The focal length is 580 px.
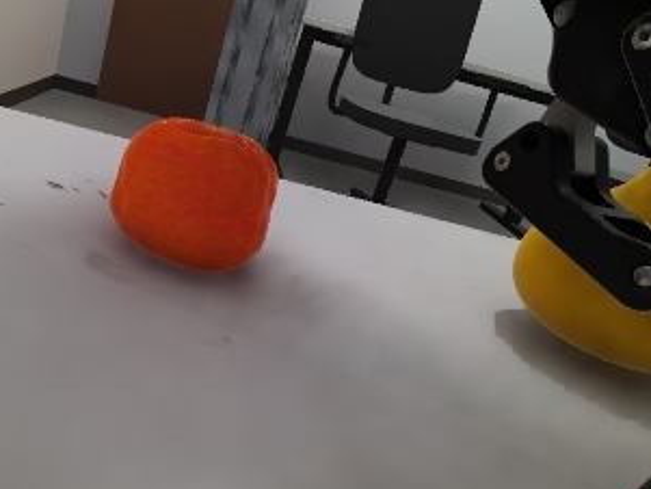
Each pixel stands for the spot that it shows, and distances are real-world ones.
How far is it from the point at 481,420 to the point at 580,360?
0.085 meters

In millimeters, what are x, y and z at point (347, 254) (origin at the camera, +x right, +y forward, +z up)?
(7, 269, -3)

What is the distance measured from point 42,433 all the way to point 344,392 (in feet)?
0.266

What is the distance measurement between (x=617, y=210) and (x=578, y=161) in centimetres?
1.6

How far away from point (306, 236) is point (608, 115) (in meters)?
0.147

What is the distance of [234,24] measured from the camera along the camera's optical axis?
0.722 meters

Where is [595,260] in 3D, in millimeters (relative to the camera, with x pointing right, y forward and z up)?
(62, 150, -3)

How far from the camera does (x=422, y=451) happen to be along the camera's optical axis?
155 mm

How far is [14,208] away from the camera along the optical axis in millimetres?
197

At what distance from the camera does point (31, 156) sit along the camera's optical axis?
0.824ft

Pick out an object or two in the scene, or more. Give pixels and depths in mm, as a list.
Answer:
- orange fruit (219,187): 186 mm

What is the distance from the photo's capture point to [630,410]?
21.8cm

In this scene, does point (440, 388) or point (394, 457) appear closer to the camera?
point (394, 457)

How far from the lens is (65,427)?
0.383 feet

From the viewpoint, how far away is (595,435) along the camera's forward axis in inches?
7.61

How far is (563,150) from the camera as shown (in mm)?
163
